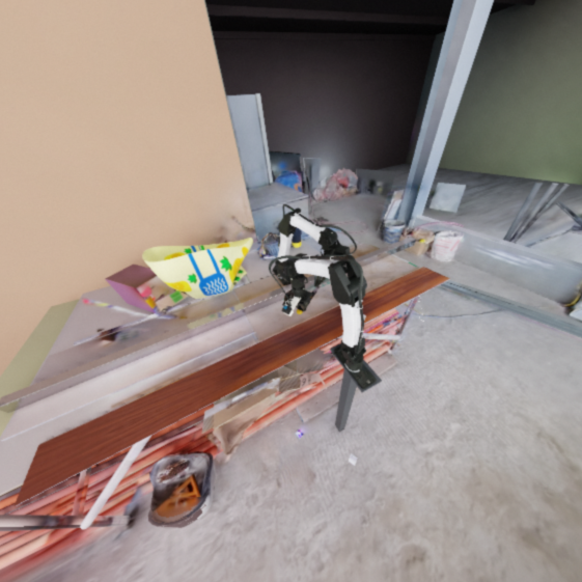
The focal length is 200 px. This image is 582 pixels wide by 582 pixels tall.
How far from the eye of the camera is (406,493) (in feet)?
3.367

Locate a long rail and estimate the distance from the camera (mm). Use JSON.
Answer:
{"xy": [194, 330], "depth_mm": 1006}

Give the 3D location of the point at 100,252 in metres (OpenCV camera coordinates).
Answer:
(-1.308, -0.238, 1.454)

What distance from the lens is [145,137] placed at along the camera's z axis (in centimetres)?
127.8

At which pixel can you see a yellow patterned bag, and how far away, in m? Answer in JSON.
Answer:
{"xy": [208, 272], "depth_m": 1.144}

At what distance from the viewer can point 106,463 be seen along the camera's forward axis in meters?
1.300

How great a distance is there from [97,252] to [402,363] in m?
2.517

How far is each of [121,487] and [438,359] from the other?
250.8cm

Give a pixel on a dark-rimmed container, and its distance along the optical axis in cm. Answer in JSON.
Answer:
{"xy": [159, 516], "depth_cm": 99.1}

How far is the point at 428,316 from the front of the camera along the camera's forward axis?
2035 mm

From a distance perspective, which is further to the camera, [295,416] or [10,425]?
[295,416]

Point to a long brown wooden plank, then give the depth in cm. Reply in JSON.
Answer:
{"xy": [228, 375], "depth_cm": 81.1}

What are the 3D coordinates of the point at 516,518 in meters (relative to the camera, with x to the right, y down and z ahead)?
(1.223, 1.236, 0.898)

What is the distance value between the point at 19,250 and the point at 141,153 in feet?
3.117

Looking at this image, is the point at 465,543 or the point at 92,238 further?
the point at 92,238

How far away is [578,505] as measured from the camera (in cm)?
90.2

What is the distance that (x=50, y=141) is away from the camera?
114.6 centimetres

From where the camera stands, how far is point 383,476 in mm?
1097

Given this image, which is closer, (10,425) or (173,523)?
(10,425)

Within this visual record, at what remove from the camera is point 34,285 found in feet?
4.587

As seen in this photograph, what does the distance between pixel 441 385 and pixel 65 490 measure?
2649mm
